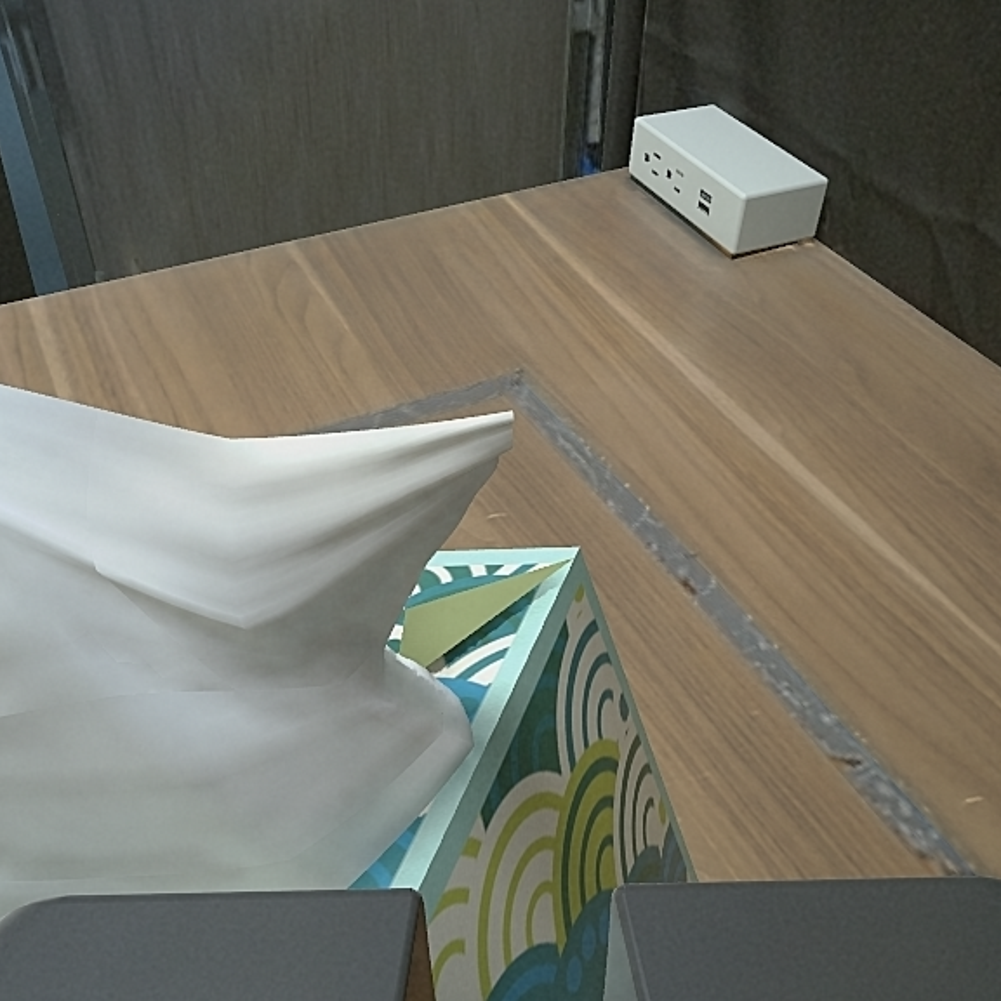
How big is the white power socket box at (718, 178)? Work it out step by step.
Actual size ≈ 15.7 cm
Opposite edges: (634, 122), (807, 238)
Size in the image = √((807 − 634)² + (238 − 122)²) = 208 px
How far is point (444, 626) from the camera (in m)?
0.175
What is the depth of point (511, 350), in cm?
68.1
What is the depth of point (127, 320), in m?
0.703
